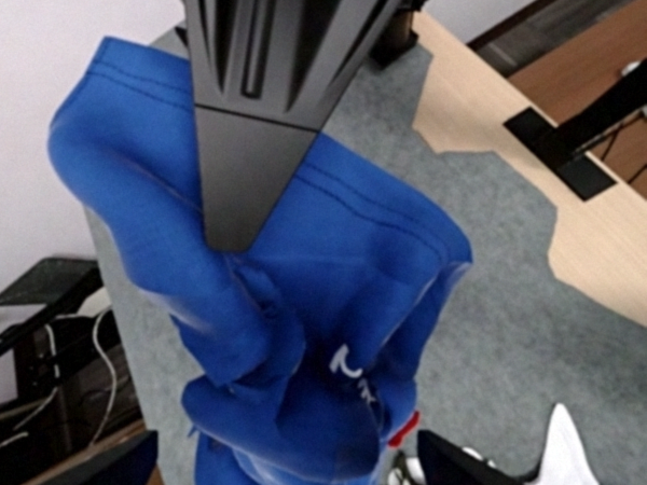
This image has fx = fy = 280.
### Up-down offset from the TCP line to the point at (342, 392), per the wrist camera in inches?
up by 0.4

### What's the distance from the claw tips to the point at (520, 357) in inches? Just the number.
12.0

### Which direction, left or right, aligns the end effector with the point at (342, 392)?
right

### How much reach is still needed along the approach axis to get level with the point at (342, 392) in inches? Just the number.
0.4

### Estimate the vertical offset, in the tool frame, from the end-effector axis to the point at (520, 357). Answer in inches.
down by 2.9

